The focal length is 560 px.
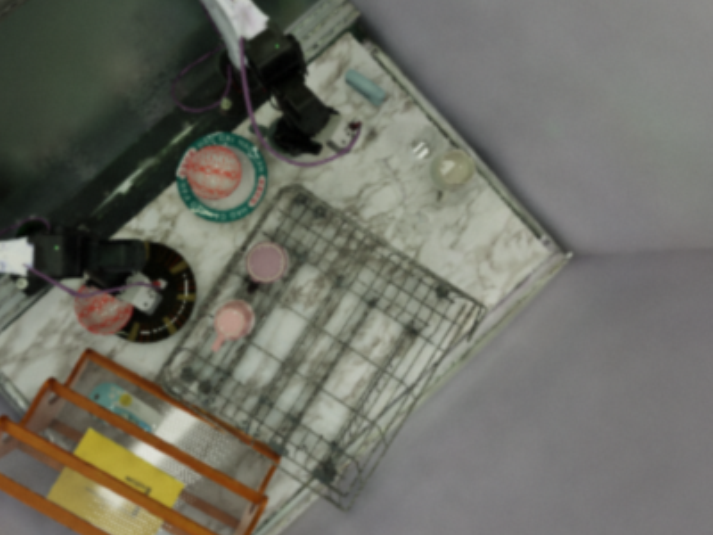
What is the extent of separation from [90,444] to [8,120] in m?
0.745

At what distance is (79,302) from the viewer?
3.697 feet

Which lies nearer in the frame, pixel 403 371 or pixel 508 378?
pixel 508 378

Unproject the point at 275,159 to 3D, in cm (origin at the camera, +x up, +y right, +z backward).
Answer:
(25.2, -19.2, -126.7)

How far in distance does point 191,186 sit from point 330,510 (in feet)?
2.443

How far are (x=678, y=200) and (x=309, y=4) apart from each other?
87.8cm

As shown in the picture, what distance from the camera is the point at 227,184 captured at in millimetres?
1234

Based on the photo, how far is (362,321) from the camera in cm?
125.5

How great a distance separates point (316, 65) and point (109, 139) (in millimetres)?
507

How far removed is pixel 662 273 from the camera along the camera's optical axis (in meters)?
0.973

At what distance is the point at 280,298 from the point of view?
1274 millimetres

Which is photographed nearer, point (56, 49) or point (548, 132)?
point (548, 132)

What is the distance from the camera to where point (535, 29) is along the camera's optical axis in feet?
2.783

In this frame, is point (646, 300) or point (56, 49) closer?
point (646, 300)

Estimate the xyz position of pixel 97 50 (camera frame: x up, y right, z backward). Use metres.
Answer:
(0.502, -0.603, -1.224)

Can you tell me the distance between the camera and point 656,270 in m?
0.997

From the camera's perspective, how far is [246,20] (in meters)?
0.851
